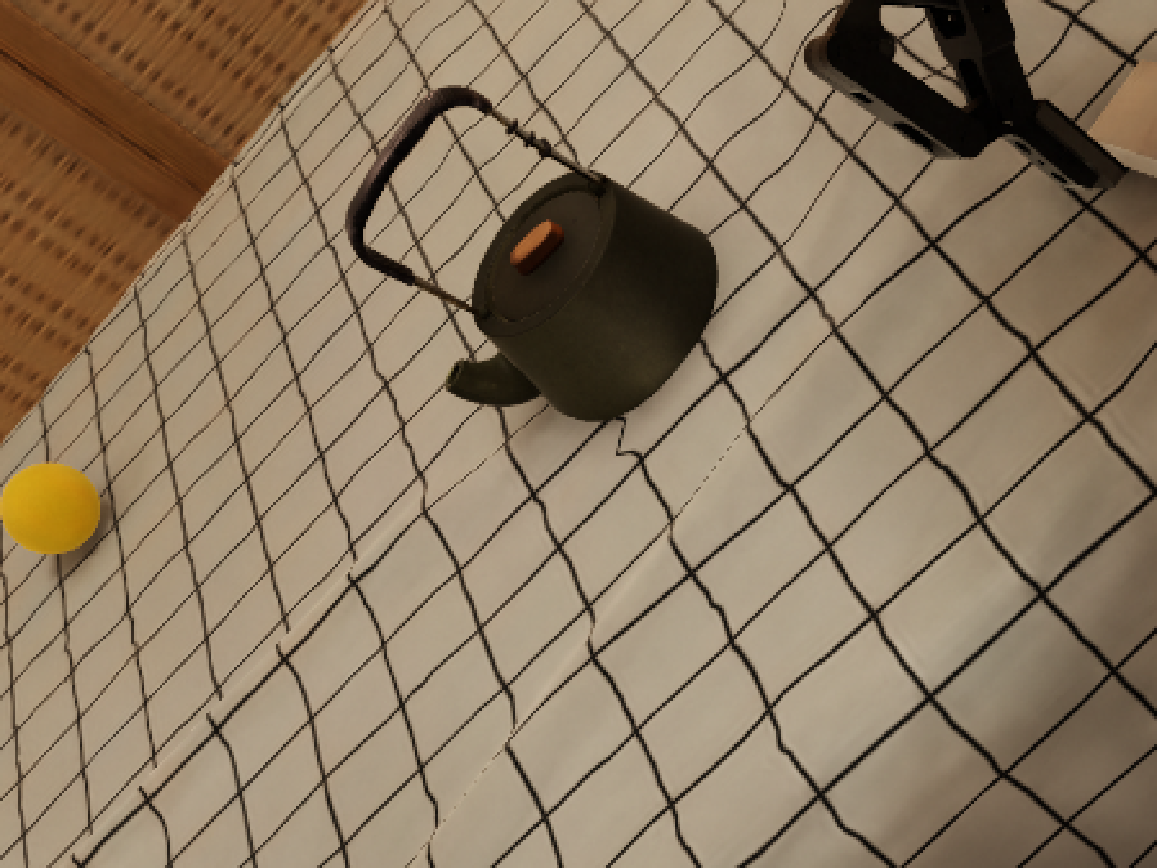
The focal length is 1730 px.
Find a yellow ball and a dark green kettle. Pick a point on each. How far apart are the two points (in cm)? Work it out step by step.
Yellow ball: pixel (57, 518), depth ≈ 92.8 cm
Dark green kettle: pixel (570, 356), depth ≈ 67.9 cm
Difference in the image plane ≈ 31.9 cm
Depth difference = 92.8 − 67.9 = 24.9 cm
Distance = √(difference in the image plane² + depth difference²) = √(31.9² + 24.9²) = 40.5 cm
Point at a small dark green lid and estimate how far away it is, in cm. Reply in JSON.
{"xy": [516, 292], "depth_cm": 69.0}
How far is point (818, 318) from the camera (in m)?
0.65
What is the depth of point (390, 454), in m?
0.79
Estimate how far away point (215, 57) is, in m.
1.30
